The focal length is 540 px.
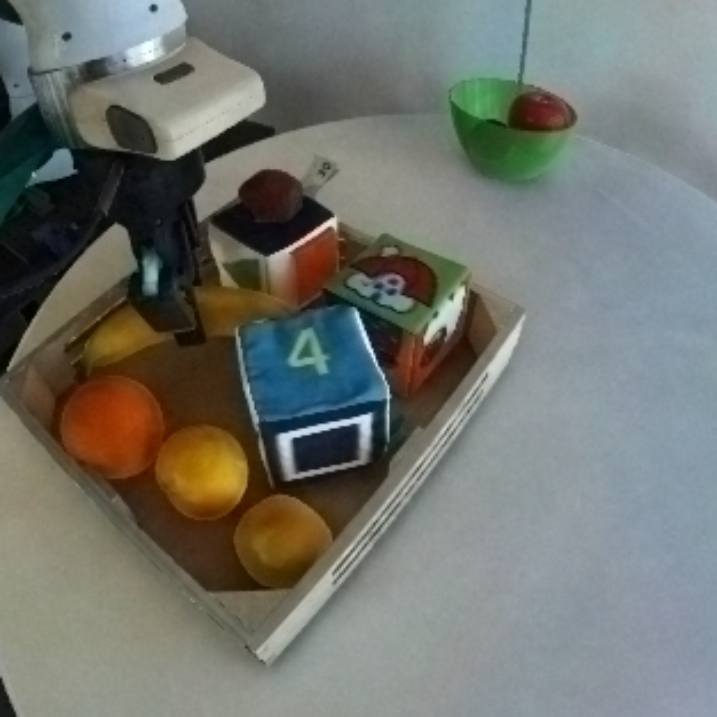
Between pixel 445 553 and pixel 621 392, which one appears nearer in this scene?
pixel 445 553

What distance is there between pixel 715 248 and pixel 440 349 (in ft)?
1.387

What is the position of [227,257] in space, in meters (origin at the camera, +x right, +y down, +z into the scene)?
(-0.104, -0.082, 0.421)

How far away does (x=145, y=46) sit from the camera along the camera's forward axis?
21.2cm

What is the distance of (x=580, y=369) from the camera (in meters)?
0.430

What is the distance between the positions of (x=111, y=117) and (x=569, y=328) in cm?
39.6

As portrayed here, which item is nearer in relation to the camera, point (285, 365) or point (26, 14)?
point (26, 14)

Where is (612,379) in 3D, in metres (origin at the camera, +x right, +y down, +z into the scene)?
(0.215, 0.016, 0.424)

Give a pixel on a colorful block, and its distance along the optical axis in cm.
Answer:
(418, 321), 34.3 cm

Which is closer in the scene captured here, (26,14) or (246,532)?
(26,14)

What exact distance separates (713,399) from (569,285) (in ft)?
0.573

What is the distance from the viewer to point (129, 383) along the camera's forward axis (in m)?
0.332

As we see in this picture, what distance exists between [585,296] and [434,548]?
0.947 ft

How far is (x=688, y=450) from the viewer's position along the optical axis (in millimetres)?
380

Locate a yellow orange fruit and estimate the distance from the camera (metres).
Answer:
(193, 475), 0.299 metres

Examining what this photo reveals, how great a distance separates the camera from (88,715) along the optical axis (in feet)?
0.818

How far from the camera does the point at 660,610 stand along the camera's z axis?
30.1 cm

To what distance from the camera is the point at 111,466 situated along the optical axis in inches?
12.15

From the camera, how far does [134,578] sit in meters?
0.312
